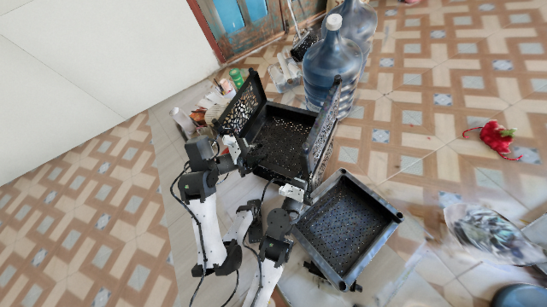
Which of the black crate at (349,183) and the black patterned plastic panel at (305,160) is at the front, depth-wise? The black patterned plastic panel.
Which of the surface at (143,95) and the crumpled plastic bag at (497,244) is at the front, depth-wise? The crumpled plastic bag at (497,244).
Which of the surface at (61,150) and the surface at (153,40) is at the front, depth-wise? The surface at (153,40).
